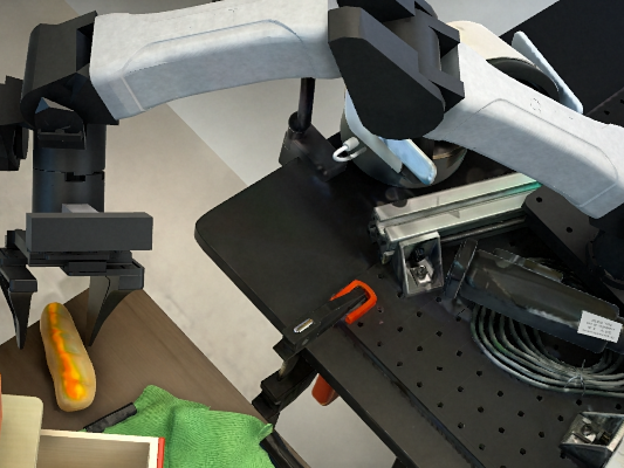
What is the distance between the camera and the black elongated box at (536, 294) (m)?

1.23 metres

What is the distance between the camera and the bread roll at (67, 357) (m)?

1.18 metres

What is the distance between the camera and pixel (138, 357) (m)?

1.22 metres

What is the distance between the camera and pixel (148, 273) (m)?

2.11 metres

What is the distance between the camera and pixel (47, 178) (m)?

1.11 metres

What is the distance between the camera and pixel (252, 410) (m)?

1.21 metres

